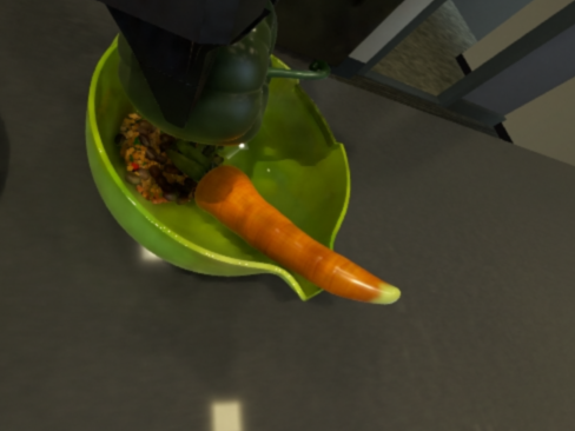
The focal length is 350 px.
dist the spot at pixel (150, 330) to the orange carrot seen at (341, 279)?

about 5.1 in

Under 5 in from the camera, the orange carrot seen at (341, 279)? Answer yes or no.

no

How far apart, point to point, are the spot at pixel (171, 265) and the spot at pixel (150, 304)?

about 1.2 in

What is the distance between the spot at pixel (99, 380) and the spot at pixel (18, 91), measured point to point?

about 8.4 in

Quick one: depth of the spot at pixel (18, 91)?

about 8.7 in

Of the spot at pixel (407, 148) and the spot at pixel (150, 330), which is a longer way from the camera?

the spot at pixel (407, 148)

